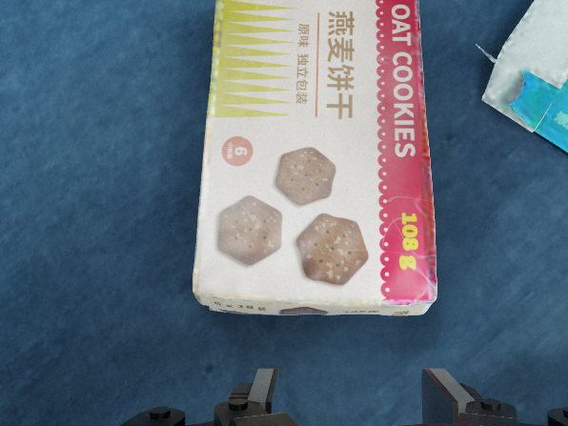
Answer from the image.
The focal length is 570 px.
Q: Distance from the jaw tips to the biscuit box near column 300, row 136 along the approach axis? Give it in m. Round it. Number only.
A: 0.06
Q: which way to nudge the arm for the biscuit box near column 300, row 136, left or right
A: left
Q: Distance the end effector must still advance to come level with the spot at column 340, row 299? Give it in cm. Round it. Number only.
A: 4
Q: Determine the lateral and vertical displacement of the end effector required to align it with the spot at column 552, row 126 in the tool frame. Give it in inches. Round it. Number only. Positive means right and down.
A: 5, -4
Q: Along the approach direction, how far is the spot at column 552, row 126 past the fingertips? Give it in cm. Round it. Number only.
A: 11
